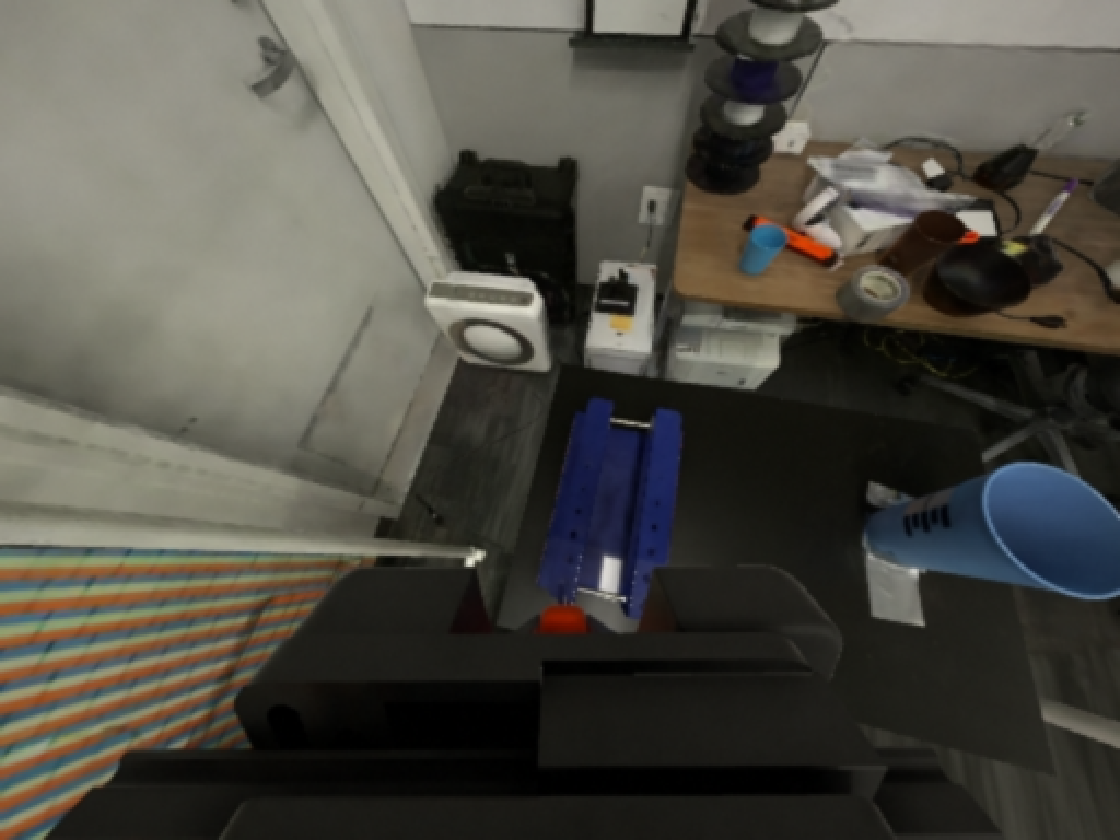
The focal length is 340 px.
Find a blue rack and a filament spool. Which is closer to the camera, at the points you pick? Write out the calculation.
Blue rack: at (617, 528), depth ≈ 37.9 cm
Filament spool: at (707, 143), depth ≈ 88.2 cm
Comparison: 37.9 < 88.2
Closer: blue rack
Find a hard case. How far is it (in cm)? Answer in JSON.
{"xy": [477, 200], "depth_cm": 115.9}
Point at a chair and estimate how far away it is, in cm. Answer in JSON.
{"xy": [1107, 370], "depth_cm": 89.3}
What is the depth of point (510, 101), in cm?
107.9
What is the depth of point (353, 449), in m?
1.23
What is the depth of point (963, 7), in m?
0.74
